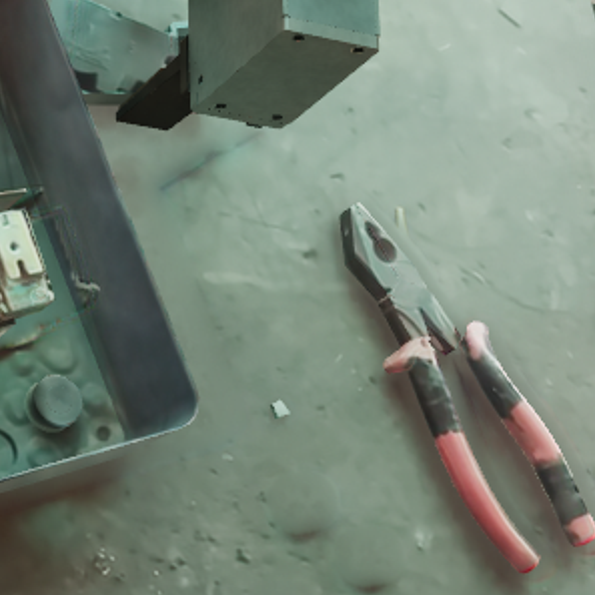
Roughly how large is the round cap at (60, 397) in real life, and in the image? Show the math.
Physical span ≈ 2.5 cm
Edge pixels: (30, 418), (77, 387)
Span in pixels = √((77 - 30)² + (418 - 387)²) = 56 px
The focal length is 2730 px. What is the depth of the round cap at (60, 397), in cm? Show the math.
Depth = focal length · physical span / span in pixels = 2730 · 2.5 / 56 = 121.9 cm
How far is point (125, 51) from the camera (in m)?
1.240
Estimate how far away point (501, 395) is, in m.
1.280
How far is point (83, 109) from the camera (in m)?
1.167
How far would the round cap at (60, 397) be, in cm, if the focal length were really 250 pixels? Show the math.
Depth = focal length · physical span / span in pixels = 250 · 2.5 / 56 = 11.2 cm
